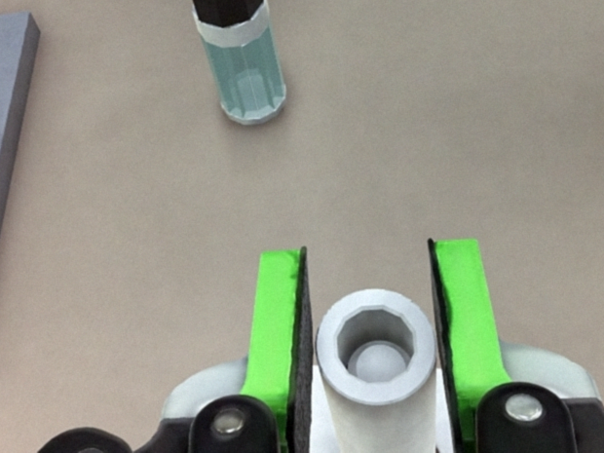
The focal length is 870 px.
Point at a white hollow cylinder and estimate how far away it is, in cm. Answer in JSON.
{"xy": [384, 416], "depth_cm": 15.5}
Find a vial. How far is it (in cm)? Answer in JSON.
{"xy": [234, 54], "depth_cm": 31.1}
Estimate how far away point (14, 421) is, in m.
0.283
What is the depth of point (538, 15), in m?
0.358
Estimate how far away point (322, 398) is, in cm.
23.1
